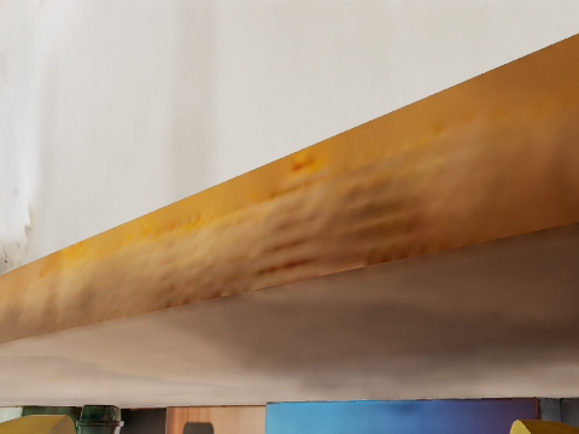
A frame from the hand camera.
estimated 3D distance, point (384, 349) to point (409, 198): 4.9 cm
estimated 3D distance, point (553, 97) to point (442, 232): 1.7 cm
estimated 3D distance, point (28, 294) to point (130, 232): 4.9 cm
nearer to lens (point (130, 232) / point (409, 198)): point (409, 198)
